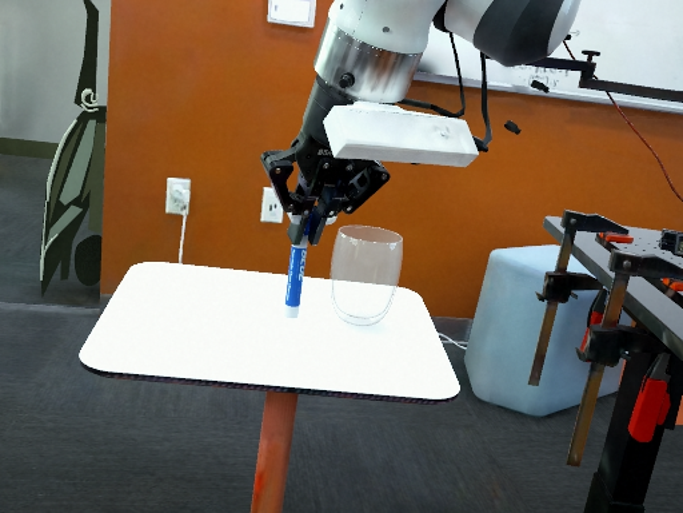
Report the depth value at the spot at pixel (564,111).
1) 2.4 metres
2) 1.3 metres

1)

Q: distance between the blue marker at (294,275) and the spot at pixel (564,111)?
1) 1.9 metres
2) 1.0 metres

1)

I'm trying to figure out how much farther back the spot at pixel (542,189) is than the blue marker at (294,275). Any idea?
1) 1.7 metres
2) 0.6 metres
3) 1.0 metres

1)

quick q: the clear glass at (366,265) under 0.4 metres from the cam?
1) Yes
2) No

2)

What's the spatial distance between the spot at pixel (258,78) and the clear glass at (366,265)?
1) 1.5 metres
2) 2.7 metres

1)

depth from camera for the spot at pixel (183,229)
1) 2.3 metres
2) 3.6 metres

1)

